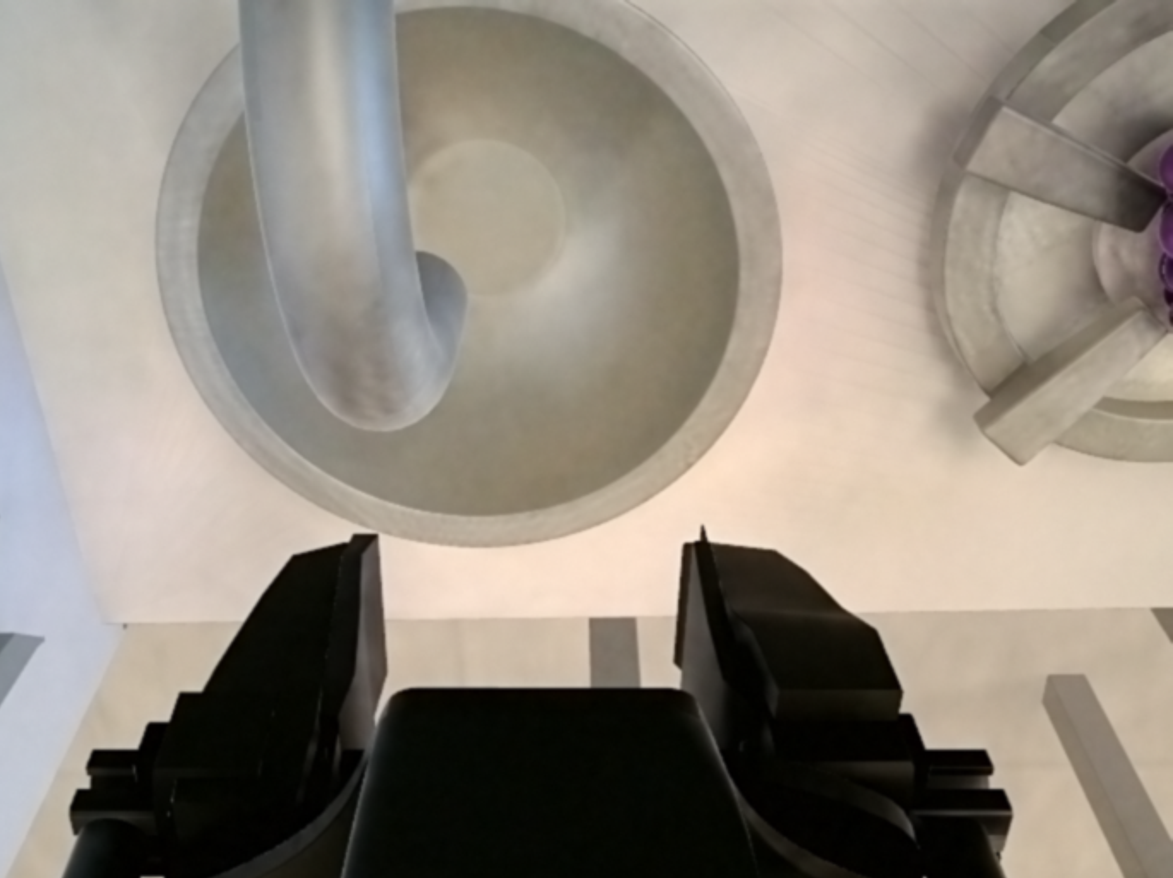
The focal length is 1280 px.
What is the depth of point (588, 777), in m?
0.095
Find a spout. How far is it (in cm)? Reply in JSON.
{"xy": [339, 278], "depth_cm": 15.9}
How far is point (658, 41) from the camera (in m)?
0.300
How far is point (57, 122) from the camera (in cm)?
31.7
